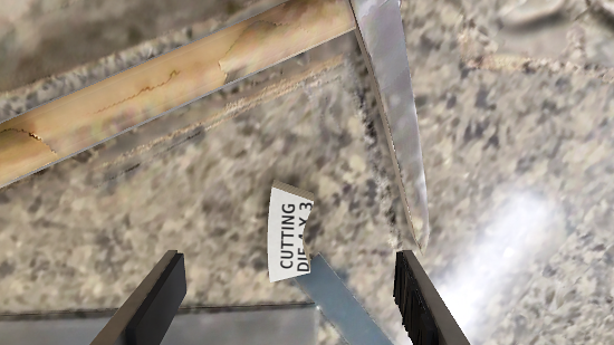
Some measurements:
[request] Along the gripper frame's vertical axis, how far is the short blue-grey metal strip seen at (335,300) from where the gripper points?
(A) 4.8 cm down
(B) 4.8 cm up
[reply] A
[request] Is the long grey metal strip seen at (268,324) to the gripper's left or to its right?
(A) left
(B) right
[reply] A
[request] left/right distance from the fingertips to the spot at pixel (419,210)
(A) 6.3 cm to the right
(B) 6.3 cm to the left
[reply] A
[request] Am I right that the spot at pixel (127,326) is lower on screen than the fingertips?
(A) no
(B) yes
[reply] B
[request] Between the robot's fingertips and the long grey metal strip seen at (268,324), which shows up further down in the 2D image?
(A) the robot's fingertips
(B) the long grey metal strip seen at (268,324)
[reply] B
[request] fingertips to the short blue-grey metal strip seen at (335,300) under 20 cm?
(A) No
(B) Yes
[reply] B
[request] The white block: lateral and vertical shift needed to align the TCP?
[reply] 0.3 cm to the left, 0.9 cm up
